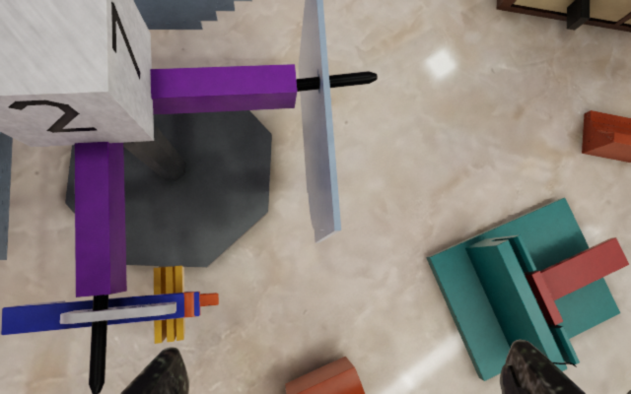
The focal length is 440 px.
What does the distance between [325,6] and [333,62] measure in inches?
2.18

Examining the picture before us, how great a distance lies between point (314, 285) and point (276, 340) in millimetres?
54

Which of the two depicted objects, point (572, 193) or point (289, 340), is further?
point (572, 193)

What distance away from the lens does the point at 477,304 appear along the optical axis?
375 mm

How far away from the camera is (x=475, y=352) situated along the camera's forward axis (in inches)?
14.51

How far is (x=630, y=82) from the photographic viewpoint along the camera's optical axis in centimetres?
43.4

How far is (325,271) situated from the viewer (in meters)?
0.38

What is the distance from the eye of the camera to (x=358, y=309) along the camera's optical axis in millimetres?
374

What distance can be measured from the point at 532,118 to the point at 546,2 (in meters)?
0.11

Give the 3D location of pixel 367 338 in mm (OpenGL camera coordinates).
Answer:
(43, -118, -372)

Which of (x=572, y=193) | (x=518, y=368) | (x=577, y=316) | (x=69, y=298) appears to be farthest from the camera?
(x=572, y=193)

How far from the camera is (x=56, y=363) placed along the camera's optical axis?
1.131 ft

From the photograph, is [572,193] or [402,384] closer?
[402,384]

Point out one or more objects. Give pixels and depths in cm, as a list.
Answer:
- vice (500, 266): 33.5 cm
- blue-grey panel (315, 21): 21.9 cm

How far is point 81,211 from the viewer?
0.19m

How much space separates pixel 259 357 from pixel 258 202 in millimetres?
126

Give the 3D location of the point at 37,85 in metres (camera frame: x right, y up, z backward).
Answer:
(-0.088, 0.036, -0.141)

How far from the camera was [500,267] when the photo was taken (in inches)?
13.20
